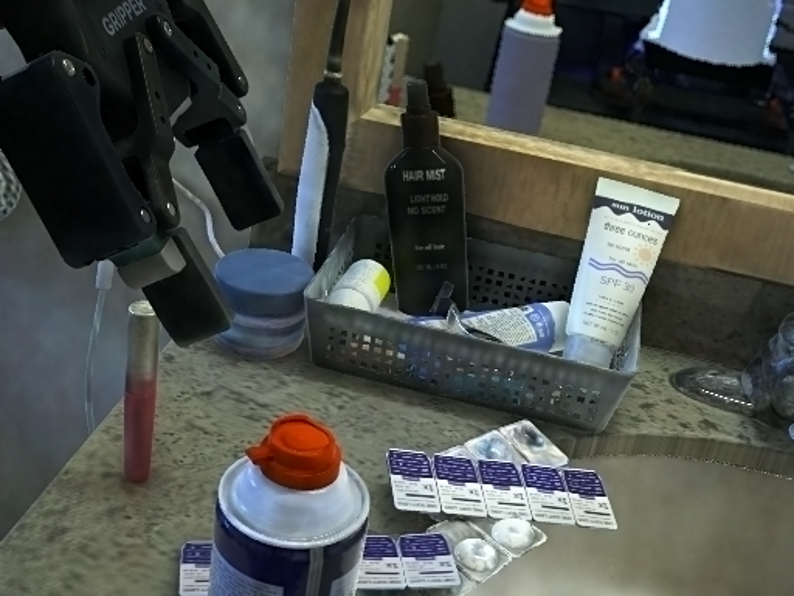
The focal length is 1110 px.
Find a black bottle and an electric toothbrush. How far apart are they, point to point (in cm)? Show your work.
Black bottle: at (427, 193), depth ≈ 82.3 cm
Electric toothbrush: at (307, 219), depth ≈ 81.8 cm
Gap in the image plane ≈ 9.0 cm
Depth gap = 82.3 - 81.8 = 0.5 cm
Distance = sqrt(gap in the image plane^2 + depth gap^2) = sqrt(9.0^2 + 0.5^2) = 9.0 cm
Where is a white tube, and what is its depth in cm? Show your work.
Pixel: (596, 298)
Edge pixels: (578, 266), (648, 283)
Size in the image = sqrt((648 - 578)^2 + (283 - 266)^2) = 72 px
Real size ≈ 5.1 cm
Depth = focal length * real size / size in the image = 1110 * 5.1 / 72 = 78.6 cm
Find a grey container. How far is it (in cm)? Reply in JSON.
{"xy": [611, 388], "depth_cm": 73.1}
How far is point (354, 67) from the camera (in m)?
0.829
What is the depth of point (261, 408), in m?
0.730
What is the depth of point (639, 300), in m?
0.806
